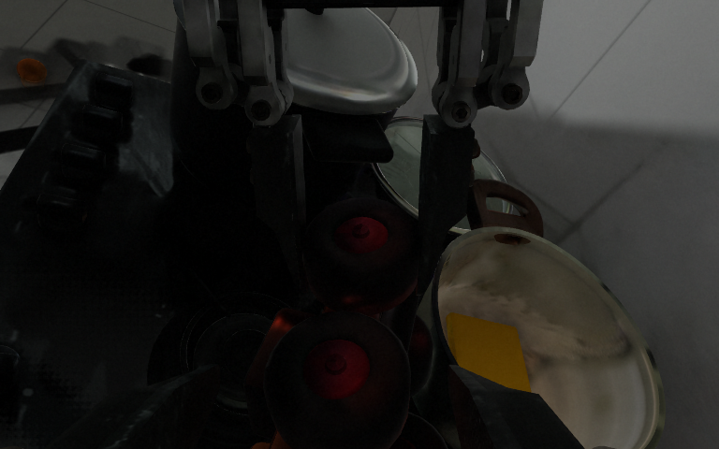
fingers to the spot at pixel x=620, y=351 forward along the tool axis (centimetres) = 28.3
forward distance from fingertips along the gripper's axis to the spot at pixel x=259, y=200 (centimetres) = 0.9
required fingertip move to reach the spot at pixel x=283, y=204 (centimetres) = left: 1.5, up: 4.8, forward: 0.9
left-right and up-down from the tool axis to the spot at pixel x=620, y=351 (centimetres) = right: 23.5, down: 8.6
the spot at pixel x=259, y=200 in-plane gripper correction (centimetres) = left: 2.2, up: 4.9
